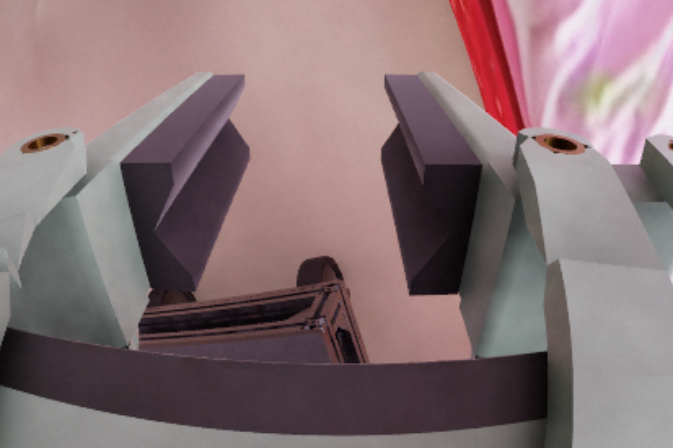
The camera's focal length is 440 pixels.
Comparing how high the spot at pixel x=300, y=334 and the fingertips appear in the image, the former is lower.
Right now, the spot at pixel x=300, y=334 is 16.3 inches from the gripper tips.
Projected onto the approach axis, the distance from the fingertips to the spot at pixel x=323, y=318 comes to 10.8 inches.
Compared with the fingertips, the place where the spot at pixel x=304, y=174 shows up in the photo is lower.
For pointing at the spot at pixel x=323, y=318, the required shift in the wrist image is down.
